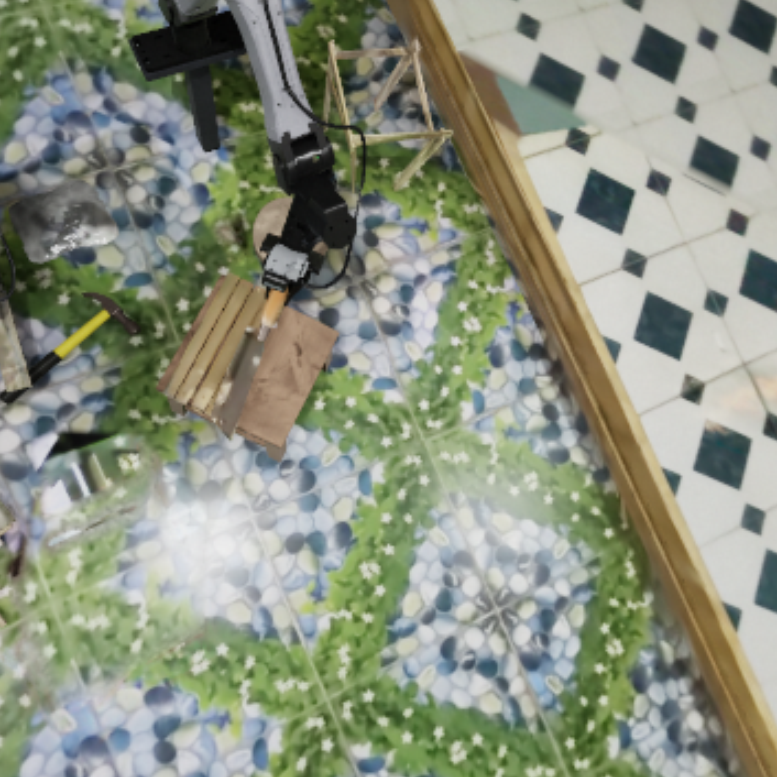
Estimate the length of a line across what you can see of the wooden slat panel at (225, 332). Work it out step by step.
True size ≈ 24.8 cm
Endpoints: (186, 404), (252, 284)
Size in the image = √((252 − 186)² + (404 − 284)²) = 137 px
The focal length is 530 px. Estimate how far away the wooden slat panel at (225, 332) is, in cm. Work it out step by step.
Distance = focal length × true size / size in the image = 530 × 24.8 / 137 = 95.9 cm
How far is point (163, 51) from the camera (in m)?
0.97
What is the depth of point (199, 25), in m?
0.93
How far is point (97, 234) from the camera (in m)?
1.20
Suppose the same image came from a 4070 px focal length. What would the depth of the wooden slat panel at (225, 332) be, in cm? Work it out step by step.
Distance = focal length × true size / size in the image = 4070 × 24.8 / 137 = 736.8 cm
